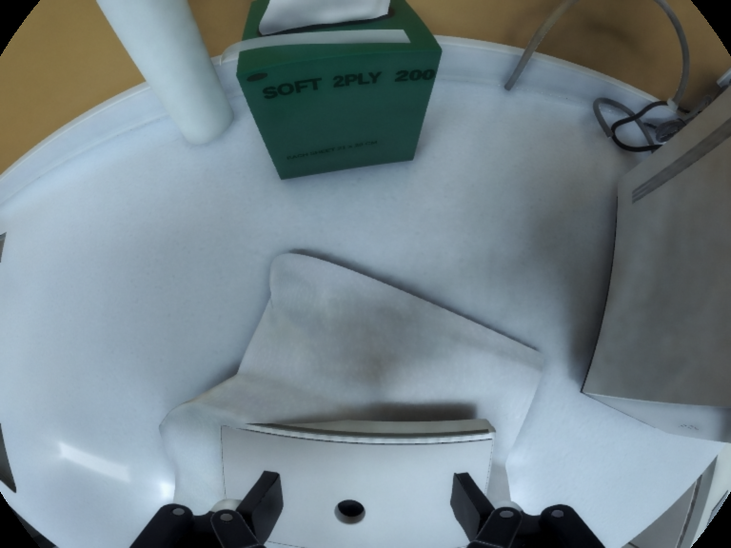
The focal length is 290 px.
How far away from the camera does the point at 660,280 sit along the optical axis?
13.9 cm

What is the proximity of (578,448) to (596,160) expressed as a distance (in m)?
0.312

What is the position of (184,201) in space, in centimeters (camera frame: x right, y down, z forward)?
(-16.7, -6.7, 22.9)

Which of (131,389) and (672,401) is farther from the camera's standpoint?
(131,389)

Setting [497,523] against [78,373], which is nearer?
[497,523]

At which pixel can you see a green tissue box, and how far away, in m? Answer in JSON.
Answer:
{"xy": [315, 68], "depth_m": 0.131}

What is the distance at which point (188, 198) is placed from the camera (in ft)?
0.752

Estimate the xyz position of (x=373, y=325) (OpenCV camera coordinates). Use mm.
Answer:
(5, 34, 193)

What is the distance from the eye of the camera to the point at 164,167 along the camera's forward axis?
0.238m

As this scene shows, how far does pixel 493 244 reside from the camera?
224 mm

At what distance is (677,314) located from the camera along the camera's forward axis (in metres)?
0.112

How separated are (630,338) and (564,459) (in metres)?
0.122

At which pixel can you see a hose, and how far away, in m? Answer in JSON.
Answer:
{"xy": [554, 17], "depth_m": 0.146}

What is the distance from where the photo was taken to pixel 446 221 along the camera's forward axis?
8.96 inches

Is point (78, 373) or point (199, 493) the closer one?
point (199, 493)

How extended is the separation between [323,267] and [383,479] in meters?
0.147

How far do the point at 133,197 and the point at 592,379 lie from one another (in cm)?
45.6

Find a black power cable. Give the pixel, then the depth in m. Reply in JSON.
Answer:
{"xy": [617, 124], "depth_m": 0.258}

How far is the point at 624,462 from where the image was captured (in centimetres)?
17.4

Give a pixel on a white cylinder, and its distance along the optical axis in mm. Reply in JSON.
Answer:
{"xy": [204, 115], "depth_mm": 212}

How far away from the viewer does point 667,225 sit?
0.142m
